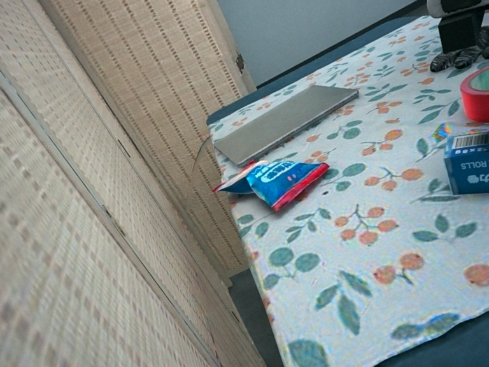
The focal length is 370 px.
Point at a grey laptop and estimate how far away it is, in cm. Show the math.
Location: (293, 119)
Edge pixels: (225, 156), (340, 87)
Size in pixels = √((340 − 225)² + (156 − 87)²) = 134 px
True size ≈ 30.7 cm
Distance from the camera = focal length × true size / size in pixels = 370 × 30.7 / 134 = 84.8 cm
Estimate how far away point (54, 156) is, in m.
0.354
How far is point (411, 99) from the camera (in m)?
0.678
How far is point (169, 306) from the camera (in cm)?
45.1
